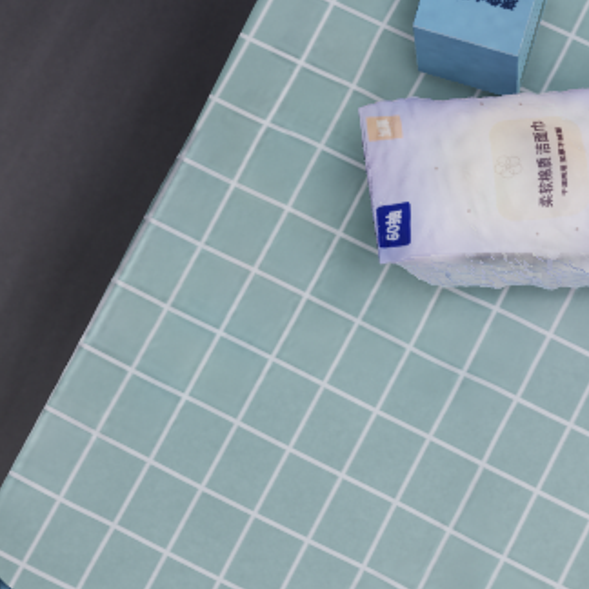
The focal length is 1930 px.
Question: Report the point-to-point distance between the point at (271, 511) and the point at (157, 537).
a. 0.08 meters
b. 0.04 meters
c. 0.05 meters
Answer: a.

Question: Report the point-to-point distance between the point at (524, 508) and the point at (273, 255).
a. 0.07 meters
b. 0.24 meters
c. 0.13 meters
d. 0.04 meters
Answer: b.

Question: Report the point-to-point distance between the point at (479, 71) and the point at (402, 169).
a. 0.41 meters
b. 0.06 meters
c. 0.22 meters
d. 0.12 meters
Answer: d.

Question: quick q: the point at (273, 255) under 2 meters from the cam?
a. Yes
b. No
Answer: a.

